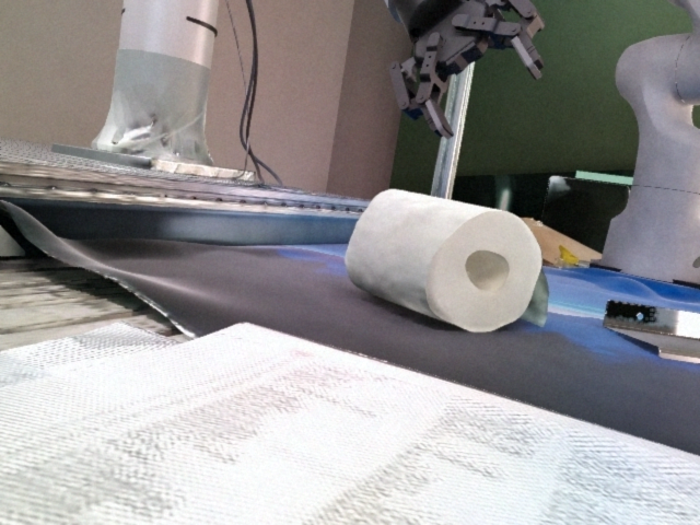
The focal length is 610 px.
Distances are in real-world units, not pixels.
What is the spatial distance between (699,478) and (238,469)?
0.164 meters

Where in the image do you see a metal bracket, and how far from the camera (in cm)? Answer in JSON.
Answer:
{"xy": [677, 342], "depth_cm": 51.0}

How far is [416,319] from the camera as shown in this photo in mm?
459

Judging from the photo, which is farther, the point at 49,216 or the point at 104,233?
the point at 104,233

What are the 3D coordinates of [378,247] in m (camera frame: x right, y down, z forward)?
(0.022, -0.011, 0.468)

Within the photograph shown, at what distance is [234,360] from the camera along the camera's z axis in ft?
0.922

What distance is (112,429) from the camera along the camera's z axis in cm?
19.8

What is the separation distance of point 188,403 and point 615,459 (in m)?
0.161

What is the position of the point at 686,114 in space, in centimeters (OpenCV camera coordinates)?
(54.3, -23.9, 98.0)

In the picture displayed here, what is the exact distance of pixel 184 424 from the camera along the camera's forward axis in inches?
8.25

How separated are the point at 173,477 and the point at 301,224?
645mm

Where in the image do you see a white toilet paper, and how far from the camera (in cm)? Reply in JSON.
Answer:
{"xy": [429, 263], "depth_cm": 41.8}

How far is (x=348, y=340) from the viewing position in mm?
370

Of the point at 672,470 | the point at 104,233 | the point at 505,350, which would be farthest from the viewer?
the point at 104,233

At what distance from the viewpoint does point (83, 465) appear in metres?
0.173

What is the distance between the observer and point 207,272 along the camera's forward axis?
515 millimetres

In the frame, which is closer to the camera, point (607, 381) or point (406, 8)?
point (607, 381)

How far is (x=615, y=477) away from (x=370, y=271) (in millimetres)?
280

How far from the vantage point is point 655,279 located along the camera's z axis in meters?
0.933
